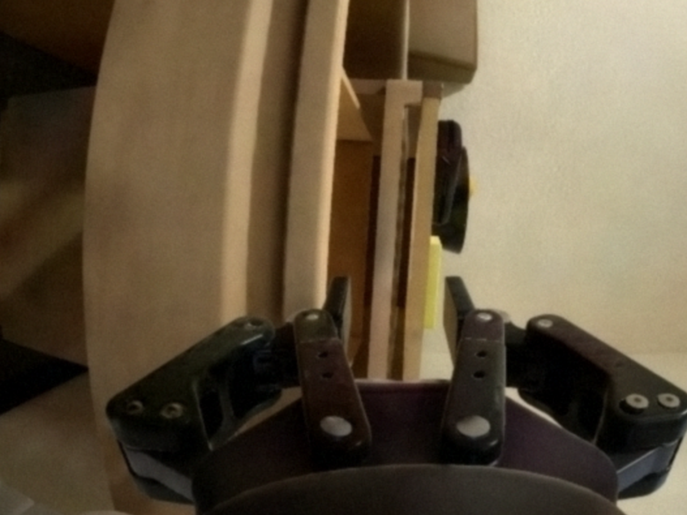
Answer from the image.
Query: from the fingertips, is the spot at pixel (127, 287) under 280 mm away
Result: Yes
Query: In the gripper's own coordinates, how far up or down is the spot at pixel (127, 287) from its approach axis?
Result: Down 10 mm
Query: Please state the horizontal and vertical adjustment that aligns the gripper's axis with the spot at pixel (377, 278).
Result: Left 18 mm, down 102 mm
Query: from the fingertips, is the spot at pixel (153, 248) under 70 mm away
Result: No
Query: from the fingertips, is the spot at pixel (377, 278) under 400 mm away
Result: Yes
